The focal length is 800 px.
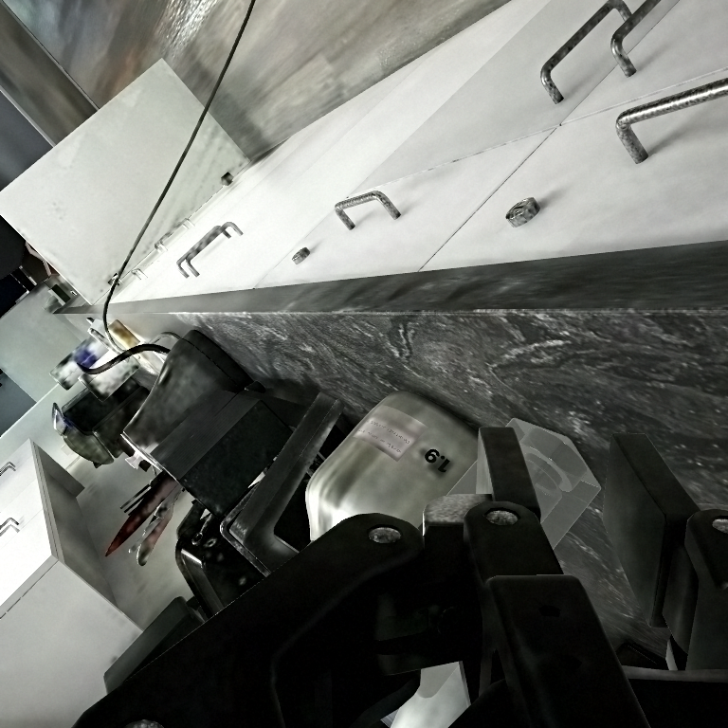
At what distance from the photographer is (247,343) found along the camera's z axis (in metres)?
0.896

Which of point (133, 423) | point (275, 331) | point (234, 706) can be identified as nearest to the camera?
point (234, 706)

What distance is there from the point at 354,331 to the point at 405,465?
0.105 metres

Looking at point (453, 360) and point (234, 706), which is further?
point (453, 360)

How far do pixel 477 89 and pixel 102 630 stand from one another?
4.775 feet

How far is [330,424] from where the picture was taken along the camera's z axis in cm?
52.1

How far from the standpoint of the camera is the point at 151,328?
57.00 inches

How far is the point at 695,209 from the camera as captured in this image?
0.349 metres

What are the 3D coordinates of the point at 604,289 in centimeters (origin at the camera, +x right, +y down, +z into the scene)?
(9.9, -3.1, 32.9)

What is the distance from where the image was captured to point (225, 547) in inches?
30.37

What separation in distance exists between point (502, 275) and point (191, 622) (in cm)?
130.8

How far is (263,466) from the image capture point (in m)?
0.790

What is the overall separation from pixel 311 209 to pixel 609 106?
1.876 ft

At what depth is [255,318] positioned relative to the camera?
773 mm

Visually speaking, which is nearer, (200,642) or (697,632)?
(200,642)

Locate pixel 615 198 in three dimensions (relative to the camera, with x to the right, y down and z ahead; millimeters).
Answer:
(131, -86, 416)

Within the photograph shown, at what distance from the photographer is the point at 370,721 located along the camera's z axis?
11.8cm
